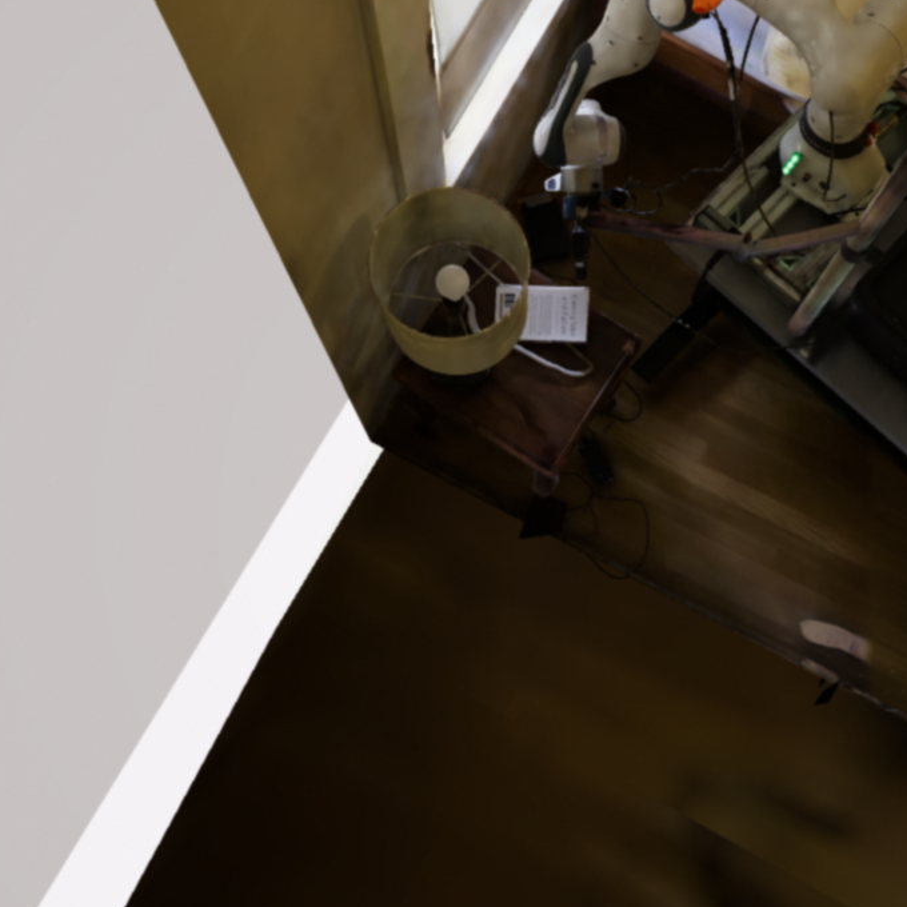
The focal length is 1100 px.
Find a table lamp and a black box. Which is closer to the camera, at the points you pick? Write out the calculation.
Table lamp: pixel (474, 214), depth ≈ 197.6 cm
Black box: pixel (539, 231), depth ≈ 293.2 cm
Depths: 197.6 < 293.2
Closer: table lamp
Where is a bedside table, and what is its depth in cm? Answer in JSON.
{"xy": [555, 411], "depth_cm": 233.9}
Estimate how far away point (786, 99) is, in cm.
247.8
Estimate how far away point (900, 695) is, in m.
2.79
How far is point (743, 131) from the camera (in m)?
3.04
